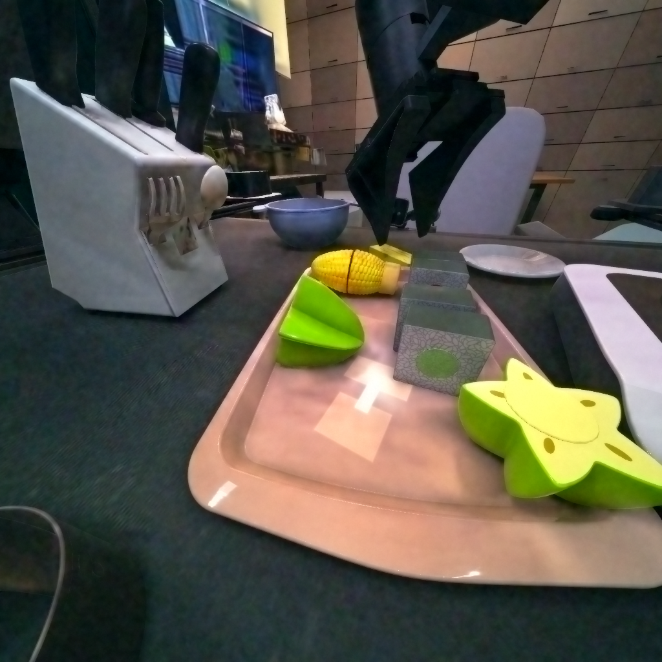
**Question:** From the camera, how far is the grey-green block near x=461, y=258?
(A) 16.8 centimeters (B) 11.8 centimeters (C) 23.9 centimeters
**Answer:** A

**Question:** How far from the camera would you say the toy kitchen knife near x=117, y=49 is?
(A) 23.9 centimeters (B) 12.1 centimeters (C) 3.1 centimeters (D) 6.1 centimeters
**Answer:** B

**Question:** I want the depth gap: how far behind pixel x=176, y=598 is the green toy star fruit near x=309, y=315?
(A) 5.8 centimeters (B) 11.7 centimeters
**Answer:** A

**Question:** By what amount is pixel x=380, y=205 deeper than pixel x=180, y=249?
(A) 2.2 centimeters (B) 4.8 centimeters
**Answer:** B

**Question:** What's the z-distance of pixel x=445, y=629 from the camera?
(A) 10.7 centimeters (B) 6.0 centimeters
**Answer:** B

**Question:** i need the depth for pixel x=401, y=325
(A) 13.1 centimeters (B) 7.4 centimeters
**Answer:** A

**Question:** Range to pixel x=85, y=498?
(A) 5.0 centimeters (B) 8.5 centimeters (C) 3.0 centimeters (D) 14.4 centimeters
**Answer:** B

